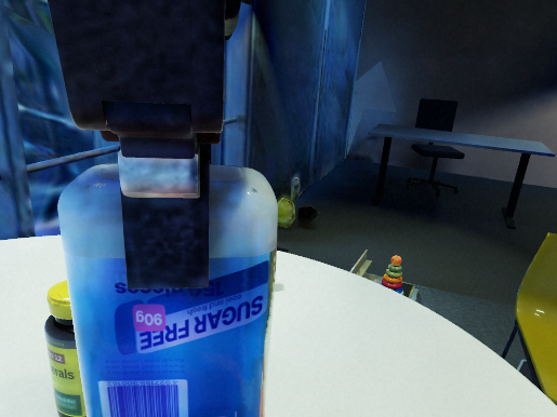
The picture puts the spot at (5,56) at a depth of 1448 mm.
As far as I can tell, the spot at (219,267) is 126 mm from the camera.
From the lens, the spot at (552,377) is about 988 mm away.
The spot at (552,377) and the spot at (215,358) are 1100 mm apart.
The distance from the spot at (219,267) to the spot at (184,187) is 33 mm.
